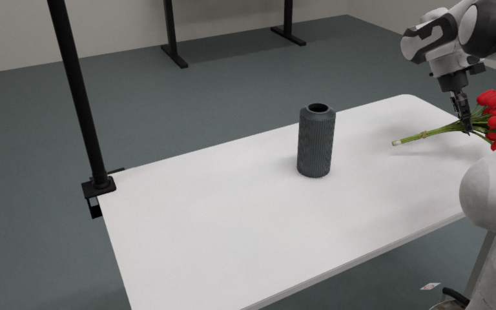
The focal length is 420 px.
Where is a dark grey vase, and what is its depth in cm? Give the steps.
Location: (314, 119)
Edge pixels: (314, 178), (318, 102)
Apparent size = √((318 - 314)² + (178 - 102)²) = 76 px
Real size ≈ 20.9 cm
Distance = focal length × real size / apparent size = 420 × 20.9 / 76 = 115.5 cm
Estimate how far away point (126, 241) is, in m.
0.99
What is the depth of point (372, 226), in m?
1.02
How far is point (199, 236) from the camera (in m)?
1.00
